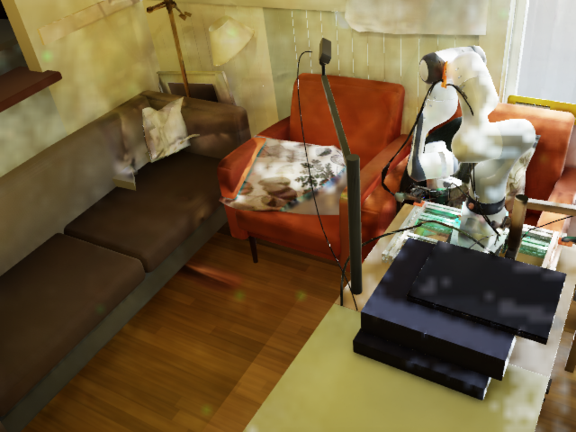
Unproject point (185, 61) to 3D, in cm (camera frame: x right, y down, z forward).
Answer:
(-61.1, -92.3, 341.2)

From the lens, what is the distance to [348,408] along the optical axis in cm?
145.6

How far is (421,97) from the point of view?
277.0 centimetres

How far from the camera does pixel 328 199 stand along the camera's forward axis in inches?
103.08

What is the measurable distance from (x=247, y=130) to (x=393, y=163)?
88.9 cm

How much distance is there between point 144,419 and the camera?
2419 mm

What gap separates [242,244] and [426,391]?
1.93 metres

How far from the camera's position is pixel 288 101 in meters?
3.19

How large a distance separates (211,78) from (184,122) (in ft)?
1.06

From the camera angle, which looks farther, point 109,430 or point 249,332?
point 249,332

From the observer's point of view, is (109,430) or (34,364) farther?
(109,430)

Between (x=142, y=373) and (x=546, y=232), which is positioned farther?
(x=142, y=373)

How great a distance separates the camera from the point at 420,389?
1.48m

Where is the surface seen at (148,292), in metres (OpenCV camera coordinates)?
(-0.664, 0.365, 2.709)

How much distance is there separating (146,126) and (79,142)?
346 millimetres

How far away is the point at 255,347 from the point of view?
266.2cm

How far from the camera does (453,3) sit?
2.41m
